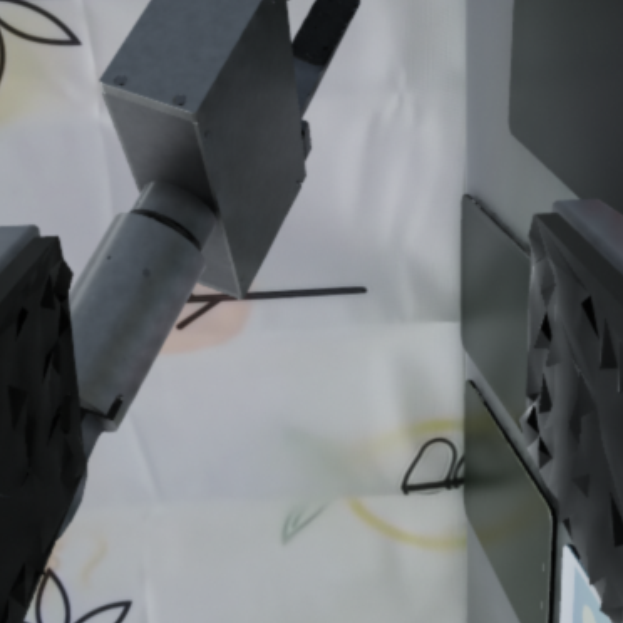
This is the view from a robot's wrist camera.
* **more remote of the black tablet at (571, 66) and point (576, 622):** point (576, 622)
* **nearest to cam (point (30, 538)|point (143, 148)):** point (30, 538)
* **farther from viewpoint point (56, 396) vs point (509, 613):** point (509, 613)
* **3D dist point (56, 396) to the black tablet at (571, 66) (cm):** 54.8
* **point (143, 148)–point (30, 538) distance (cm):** 38.3
